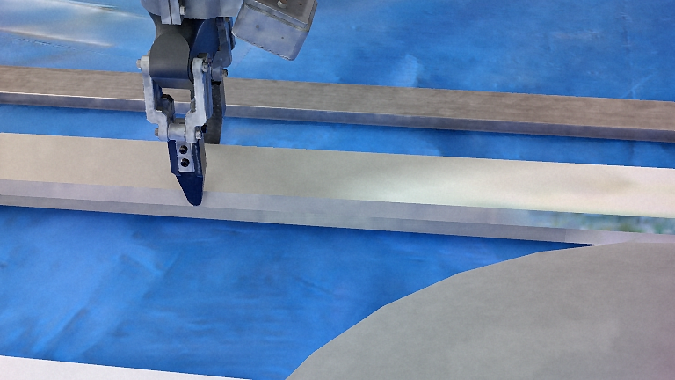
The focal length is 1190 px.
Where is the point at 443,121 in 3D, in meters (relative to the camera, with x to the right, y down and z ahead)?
(0.077, -0.050, 0.870)

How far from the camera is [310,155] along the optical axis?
800 mm

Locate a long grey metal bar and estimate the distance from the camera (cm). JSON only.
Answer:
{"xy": [627, 123], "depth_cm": 85.7}

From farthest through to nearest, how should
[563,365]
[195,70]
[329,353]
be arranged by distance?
1. [195,70]
2. [329,353]
3. [563,365]

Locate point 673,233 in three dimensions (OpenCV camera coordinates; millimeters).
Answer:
(211, 27, 750)

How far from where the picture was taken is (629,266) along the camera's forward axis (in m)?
0.374

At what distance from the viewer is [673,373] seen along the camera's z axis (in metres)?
0.326

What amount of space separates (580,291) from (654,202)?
1.365 feet

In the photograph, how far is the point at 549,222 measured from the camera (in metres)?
0.756

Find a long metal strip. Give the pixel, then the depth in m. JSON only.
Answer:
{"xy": [48, 171], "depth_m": 0.792}

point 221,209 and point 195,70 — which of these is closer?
point 195,70

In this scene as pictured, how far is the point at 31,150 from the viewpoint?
810 millimetres

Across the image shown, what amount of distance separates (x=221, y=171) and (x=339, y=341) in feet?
1.421

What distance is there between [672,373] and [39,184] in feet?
1.788

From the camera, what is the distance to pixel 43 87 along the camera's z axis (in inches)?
35.78

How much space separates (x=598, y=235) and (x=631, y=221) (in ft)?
0.084

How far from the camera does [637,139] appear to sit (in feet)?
2.815

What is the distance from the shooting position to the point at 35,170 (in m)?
0.793

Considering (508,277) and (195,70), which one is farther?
(195,70)
